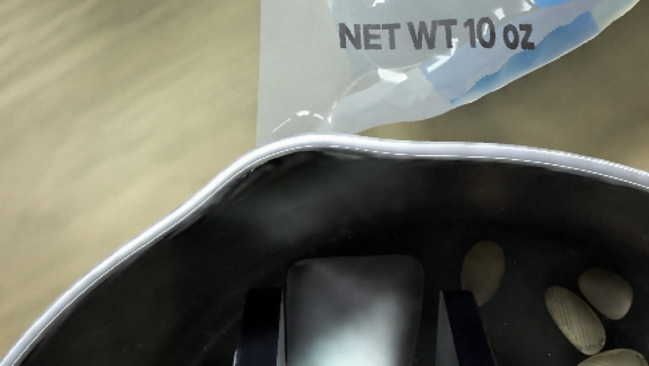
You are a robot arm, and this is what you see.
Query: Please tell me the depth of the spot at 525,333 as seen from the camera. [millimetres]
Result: 190 millimetres, roughly.
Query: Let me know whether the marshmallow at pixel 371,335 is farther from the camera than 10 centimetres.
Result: yes
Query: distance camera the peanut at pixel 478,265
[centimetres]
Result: Somewhere near 18.6 centimetres.
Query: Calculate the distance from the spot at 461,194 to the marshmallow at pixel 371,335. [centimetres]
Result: About 3.2 centimetres.
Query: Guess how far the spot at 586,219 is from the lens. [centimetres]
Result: About 16.0 centimetres from the camera.
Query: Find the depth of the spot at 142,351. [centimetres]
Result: Around 17.5 centimetres.
